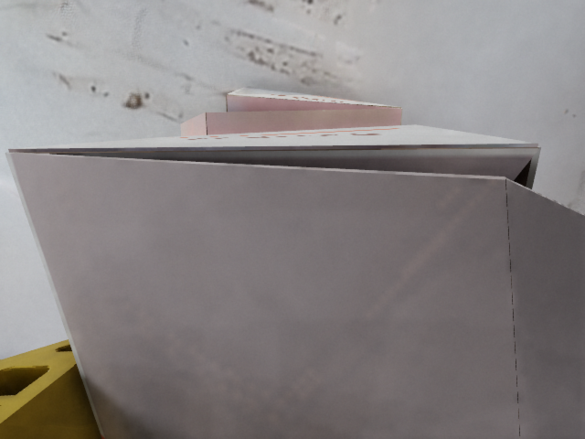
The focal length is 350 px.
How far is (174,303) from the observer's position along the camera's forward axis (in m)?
0.046

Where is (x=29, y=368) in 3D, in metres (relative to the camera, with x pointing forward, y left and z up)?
(0.071, 0.053, -0.030)

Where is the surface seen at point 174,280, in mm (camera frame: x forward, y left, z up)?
(44, 15, -8)

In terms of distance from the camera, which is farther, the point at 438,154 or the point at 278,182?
the point at 438,154

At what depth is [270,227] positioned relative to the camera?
35 mm

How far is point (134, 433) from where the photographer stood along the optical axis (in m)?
0.063

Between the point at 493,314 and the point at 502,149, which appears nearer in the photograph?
the point at 493,314

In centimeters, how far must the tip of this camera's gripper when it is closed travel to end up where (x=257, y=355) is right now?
5.6

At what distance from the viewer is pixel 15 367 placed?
7.1cm

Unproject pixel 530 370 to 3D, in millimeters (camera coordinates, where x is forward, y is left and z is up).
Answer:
(27, -19, -12)

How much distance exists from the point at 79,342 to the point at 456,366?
6.3cm

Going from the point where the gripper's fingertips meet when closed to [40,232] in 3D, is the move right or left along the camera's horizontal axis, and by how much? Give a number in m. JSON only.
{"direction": "left", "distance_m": 0.040}

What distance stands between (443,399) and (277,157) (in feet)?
0.124

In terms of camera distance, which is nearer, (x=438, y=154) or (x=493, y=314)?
(x=493, y=314)

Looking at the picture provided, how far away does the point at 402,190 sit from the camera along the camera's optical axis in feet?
0.092

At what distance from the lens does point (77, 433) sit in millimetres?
71

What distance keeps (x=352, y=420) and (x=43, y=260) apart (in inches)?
2.19

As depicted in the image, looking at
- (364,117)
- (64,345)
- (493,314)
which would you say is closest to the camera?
(493,314)

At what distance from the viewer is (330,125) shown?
144mm

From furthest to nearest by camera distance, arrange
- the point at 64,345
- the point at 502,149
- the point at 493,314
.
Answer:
the point at 64,345, the point at 502,149, the point at 493,314

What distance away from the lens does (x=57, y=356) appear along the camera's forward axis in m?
0.075

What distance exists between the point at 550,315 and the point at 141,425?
0.210 ft

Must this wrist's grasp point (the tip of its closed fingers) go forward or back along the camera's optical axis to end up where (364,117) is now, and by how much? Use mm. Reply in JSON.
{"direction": "forward", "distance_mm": 47}

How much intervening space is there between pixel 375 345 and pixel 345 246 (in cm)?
1.0

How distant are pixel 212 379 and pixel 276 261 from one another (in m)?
0.023

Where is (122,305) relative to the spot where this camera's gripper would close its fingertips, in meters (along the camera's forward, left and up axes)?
(-0.044, 0.024, 0.020)

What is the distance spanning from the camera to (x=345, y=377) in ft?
0.121
